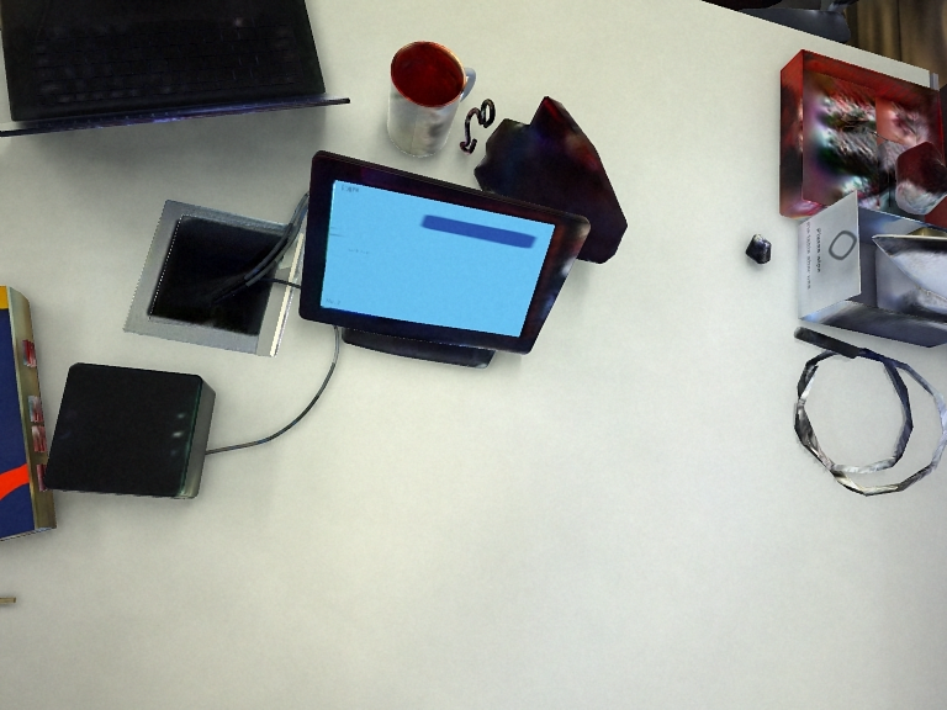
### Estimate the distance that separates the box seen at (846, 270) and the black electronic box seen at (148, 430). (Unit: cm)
81.8

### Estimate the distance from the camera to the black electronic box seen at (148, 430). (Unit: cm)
57.1

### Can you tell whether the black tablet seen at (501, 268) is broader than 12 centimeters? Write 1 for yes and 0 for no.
1

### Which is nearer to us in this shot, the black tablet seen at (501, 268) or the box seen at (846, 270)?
black tablet

